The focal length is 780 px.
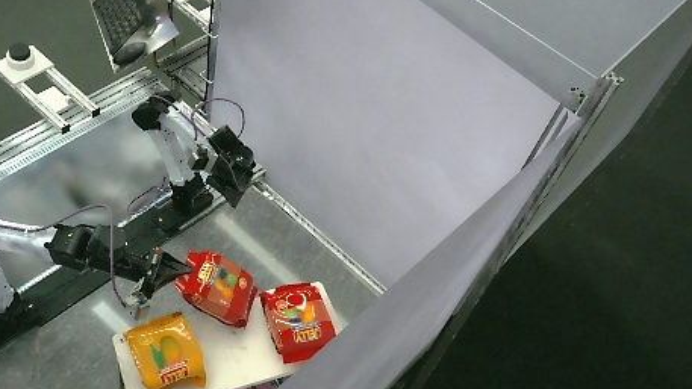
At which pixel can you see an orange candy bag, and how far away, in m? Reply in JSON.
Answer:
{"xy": [179, 353], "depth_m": 1.613}

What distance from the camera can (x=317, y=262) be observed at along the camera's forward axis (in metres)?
2.317

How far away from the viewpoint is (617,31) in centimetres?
289.9

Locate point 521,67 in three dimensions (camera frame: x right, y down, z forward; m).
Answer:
(0.383, -0.278, 1.727)

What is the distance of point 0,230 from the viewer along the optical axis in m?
1.596

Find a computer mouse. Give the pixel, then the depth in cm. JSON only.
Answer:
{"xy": [130, 50], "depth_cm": 217.7}

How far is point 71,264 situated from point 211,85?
3.442ft

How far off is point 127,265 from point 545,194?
0.993 meters

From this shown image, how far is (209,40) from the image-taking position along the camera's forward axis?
2.342m

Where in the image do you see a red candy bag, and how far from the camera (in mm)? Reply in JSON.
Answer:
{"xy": [235, 297], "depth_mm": 1710}

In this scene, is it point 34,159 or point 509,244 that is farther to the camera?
point 34,159

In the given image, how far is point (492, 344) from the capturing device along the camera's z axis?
3.174m

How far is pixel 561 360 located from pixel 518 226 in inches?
54.16

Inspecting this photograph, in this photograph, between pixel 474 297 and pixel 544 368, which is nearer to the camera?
pixel 474 297

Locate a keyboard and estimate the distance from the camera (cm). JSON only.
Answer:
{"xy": [127, 17], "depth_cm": 225.5}

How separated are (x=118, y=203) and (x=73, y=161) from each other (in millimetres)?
215

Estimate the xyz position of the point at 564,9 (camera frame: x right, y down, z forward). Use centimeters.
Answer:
(82.2, -69.8, 299.3)

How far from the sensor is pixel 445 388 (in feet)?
9.863

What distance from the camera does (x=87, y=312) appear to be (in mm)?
2062

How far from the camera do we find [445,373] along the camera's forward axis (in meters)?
3.047

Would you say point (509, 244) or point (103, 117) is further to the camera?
point (103, 117)
